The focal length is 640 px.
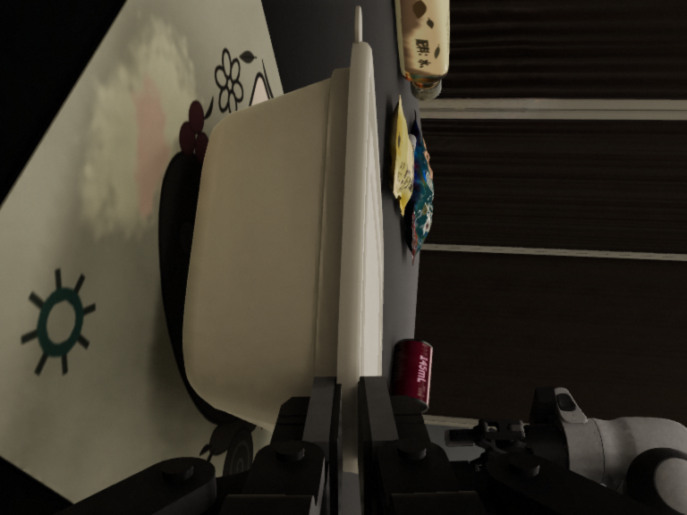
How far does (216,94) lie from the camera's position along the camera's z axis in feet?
0.754

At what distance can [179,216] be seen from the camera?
0.205 meters

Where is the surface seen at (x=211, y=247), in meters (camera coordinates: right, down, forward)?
(-0.036, -0.003, 0.176)

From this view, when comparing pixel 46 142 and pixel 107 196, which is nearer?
pixel 46 142

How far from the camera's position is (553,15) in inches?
51.91

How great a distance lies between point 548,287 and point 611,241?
0.215 m

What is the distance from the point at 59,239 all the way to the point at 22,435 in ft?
0.141

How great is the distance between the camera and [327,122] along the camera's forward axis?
176 mm

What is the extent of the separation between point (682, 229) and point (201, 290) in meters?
1.807

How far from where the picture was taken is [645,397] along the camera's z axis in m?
1.692

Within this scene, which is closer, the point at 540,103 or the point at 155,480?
the point at 155,480

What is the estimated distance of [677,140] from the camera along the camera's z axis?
143.2 centimetres

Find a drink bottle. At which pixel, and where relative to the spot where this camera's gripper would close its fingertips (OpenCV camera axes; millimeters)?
(425,50), offset (94, -282, 597)

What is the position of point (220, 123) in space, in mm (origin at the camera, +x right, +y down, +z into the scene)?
(-37, -41, 195)

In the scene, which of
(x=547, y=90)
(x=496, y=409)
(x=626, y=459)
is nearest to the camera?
(x=626, y=459)

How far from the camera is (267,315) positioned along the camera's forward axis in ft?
0.537

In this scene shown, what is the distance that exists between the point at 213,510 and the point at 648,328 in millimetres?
1870

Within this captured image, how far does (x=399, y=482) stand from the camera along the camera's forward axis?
0.102 m
